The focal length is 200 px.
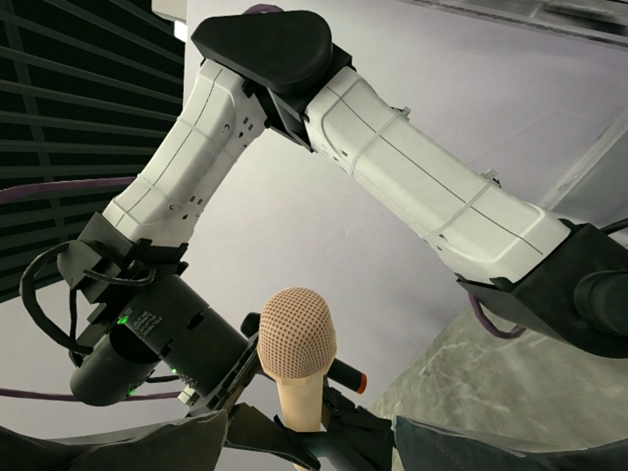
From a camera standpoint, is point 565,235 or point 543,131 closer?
point 565,235

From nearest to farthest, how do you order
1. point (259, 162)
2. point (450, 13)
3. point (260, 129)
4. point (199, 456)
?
point (199, 456), point (260, 129), point (450, 13), point (259, 162)

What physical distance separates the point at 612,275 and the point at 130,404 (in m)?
0.936

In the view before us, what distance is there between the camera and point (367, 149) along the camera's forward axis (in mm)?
164

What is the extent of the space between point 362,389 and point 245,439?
279 millimetres

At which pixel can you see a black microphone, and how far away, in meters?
(347, 378), 0.353 meters

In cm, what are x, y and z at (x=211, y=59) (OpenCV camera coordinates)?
(-9.6, -16.2, 18.4)

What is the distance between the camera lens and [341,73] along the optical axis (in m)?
0.164

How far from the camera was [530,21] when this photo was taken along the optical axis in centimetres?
31.2

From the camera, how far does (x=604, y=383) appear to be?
200 mm

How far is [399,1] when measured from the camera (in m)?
0.363

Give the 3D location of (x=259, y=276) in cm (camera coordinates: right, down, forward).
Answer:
(-19.4, 14.3, 69.8)

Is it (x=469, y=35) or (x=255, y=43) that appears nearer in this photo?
(x=255, y=43)

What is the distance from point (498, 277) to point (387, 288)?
0.435m

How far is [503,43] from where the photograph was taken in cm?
34.2

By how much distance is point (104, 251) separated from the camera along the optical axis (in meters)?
0.170

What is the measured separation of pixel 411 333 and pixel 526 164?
0.458 metres

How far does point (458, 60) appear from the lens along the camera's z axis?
14.36 inches
